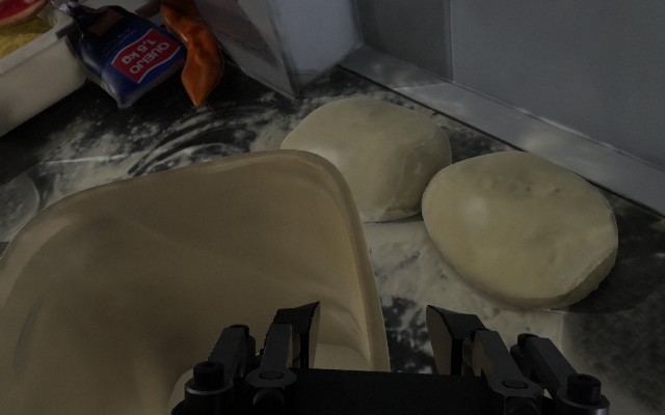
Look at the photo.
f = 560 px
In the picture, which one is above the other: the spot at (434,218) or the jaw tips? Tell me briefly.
In the picture, the spot at (434,218) is above the jaw tips.
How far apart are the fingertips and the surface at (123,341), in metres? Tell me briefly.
About 0.171 m.
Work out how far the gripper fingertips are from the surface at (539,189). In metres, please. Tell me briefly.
0.299 m away.
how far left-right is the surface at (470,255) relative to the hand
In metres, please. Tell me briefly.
Approximately 0.093 m right.
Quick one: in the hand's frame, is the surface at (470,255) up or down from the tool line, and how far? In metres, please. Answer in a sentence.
You'd move 0.028 m down.
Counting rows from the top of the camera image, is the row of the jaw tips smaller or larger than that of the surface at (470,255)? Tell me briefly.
The row number is larger for the jaw tips.
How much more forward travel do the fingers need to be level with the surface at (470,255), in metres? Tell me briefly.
0.257 m more.
